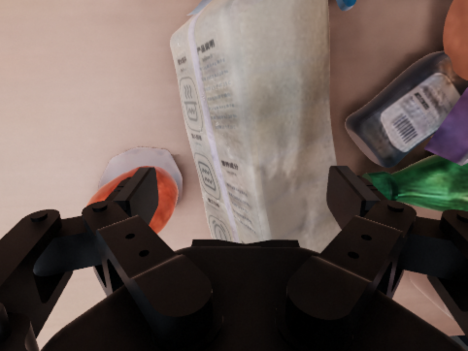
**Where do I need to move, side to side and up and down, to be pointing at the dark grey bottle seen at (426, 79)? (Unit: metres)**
Right: 0.159 m; up: 0.040 m.

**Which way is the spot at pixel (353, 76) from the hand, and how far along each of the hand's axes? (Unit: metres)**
Right: 0.113 m; up: 0.039 m; forward: 0.162 m.

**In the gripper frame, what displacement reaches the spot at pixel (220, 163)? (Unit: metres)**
Left: 0.013 m; down: 0.014 m; forward: 0.057 m.

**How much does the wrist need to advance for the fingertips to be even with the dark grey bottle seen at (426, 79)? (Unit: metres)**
Roughly 0.125 m.

